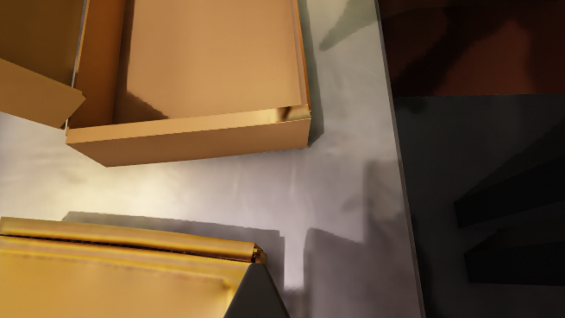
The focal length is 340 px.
Moving straight along its axis, the tool tip reaches the level of pixel (367, 307) after 47 millimetres.
The lateral offset of pixel (367, 307) from the gripper fingertips is 55 millimetres right.
In the gripper frame, the vertical correction needed to align with pixel (367, 307) is 65 millimetres down.
